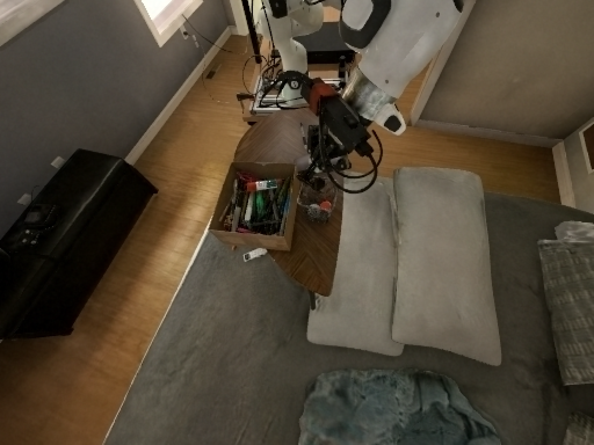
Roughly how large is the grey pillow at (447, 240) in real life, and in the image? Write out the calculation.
Actual size ≈ 71.6 cm
Edges: (446, 351), (448, 168)
Size in pixels = √((448 - 446)² + (351 - 168)²) = 183 px
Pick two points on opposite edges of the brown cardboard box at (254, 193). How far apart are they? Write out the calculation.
Actual size ≈ 25.5 cm
Edges: (250, 246), (258, 162)
Size in pixels = √((258 - 250)² + (246 - 162)²) = 84 px
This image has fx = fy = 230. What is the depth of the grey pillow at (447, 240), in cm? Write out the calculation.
Distance from the camera = focal length · actual size / size in pixels = 230 · 71.6 / 183 = 90.0 cm
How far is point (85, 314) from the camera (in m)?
1.59
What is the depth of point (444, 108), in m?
1.87
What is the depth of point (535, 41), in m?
1.37
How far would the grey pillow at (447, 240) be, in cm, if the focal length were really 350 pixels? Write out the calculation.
Distance from the camera = focal length · actual size / size in pixels = 350 · 71.6 / 183 = 136.9 cm
